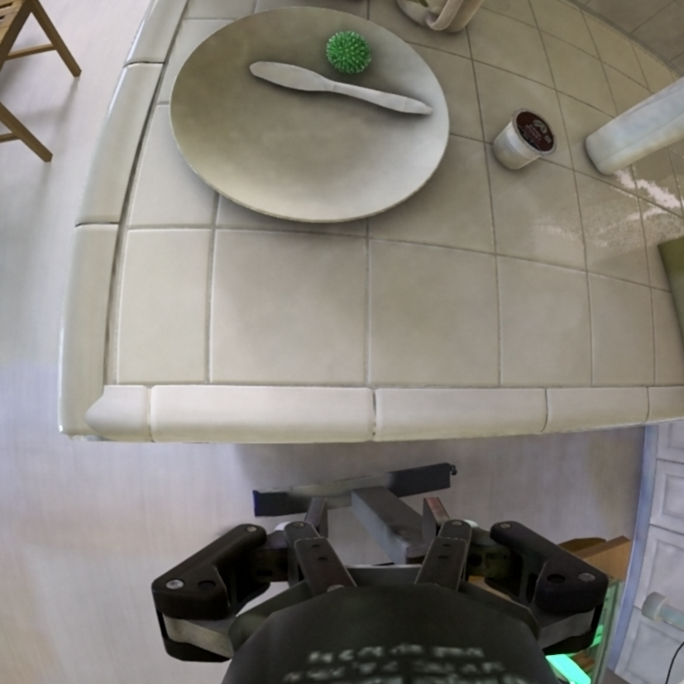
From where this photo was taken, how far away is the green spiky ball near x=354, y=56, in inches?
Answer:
~11.0 in.
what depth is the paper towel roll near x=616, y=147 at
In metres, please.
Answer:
~0.328 m.
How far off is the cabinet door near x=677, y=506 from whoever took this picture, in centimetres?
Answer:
~123.9 cm.
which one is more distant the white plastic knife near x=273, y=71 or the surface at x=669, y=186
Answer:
The surface at x=669, y=186.
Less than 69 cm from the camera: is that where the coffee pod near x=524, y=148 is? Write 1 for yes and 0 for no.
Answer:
1
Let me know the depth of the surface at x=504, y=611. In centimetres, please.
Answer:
~6.4 cm.
